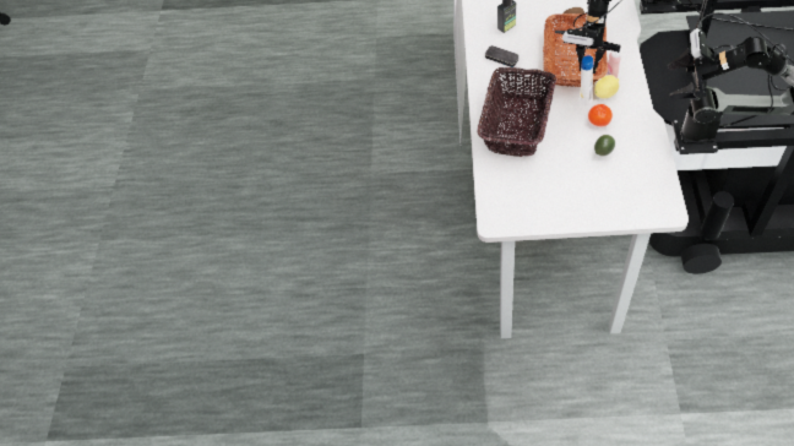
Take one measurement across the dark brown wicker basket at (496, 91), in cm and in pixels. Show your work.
Actual size ≈ 19.9 cm
Opposite edges: (484, 103), (547, 117)
Apparent size = √((547 − 484)² + (117 − 103)²) = 65 px
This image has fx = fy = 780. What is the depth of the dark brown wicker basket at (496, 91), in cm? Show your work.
Depth = focal length × actual size ÷ apparent size = 780 × 19.9 ÷ 65 = 238.8 cm
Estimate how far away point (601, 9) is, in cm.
221.5
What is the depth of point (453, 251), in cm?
308.0
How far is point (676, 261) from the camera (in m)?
3.014
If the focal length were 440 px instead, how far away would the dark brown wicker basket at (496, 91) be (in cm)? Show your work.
Depth = focal length × actual size ÷ apparent size = 440 × 19.9 ÷ 65 = 134.7 cm
